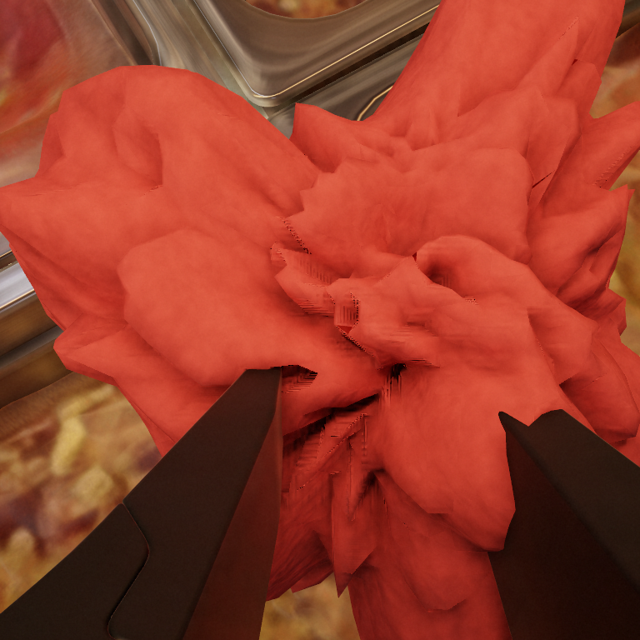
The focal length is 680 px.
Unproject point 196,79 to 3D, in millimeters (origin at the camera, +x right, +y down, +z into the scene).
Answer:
(-17, -34, 96)

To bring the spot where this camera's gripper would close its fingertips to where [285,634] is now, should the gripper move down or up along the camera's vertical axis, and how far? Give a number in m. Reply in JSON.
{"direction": "down", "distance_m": 0.103}

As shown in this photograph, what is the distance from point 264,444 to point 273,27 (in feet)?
0.623

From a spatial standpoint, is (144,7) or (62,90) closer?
(144,7)

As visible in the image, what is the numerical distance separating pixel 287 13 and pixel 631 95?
0.151 m

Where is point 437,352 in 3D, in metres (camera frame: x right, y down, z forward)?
(0.015, 0.004, 0.089)

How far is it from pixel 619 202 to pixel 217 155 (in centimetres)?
6.0

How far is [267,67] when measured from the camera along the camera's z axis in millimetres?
224

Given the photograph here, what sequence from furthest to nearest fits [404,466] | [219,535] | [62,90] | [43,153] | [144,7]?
[62,90]
[144,7]
[43,153]
[404,466]
[219,535]

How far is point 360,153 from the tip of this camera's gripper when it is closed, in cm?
3.5

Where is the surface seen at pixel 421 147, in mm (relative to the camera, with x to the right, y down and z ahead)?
(15, -26, 104)

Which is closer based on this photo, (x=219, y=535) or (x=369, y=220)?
(x=219, y=535)

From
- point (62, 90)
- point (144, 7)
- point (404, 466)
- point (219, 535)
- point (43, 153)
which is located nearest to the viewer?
point (219, 535)

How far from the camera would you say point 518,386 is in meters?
0.081

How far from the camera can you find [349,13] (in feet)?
0.750

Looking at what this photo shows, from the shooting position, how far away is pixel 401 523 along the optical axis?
0.308ft

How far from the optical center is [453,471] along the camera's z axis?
81 millimetres

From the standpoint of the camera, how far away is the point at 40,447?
10.52 inches

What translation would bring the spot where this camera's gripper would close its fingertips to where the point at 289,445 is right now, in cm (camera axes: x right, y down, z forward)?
(-0.9, 0.8, 0.4)

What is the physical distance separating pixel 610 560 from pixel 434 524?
1.35 inches

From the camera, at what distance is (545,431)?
0.075 m

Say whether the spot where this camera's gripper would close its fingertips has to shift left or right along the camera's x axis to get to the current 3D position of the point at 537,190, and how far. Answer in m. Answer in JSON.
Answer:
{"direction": "right", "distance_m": 0.027}

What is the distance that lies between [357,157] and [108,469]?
8.04 inches

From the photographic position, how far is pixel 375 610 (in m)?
0.102

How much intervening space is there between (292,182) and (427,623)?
0.211ft

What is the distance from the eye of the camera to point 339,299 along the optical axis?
0.090 meters

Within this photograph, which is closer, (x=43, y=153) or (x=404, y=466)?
(x=404, y=466)
